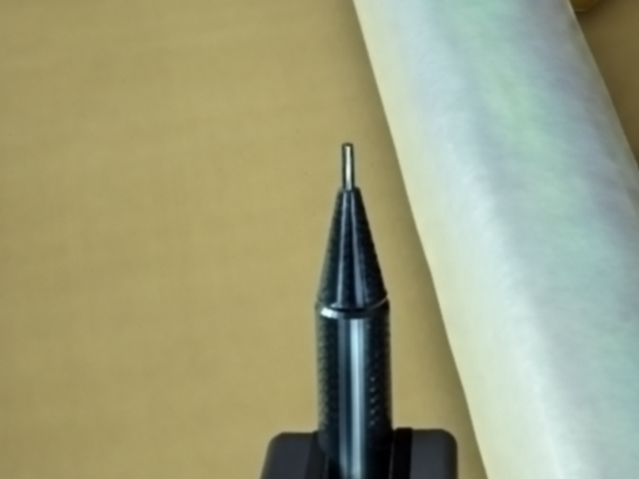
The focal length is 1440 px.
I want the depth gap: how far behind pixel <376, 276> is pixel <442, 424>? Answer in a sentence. The gap is 23.1 cm.
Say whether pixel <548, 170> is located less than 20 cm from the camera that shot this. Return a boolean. false
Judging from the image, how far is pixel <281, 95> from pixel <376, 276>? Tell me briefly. Best guess: 32.1 cm.
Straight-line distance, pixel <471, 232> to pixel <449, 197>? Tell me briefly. About 1.5 cm apart.
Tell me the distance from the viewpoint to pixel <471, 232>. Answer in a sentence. It's roughly 34.1 cm from the lens.
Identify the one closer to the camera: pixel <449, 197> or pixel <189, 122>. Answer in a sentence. The nearer one is pixel <449, 197>.
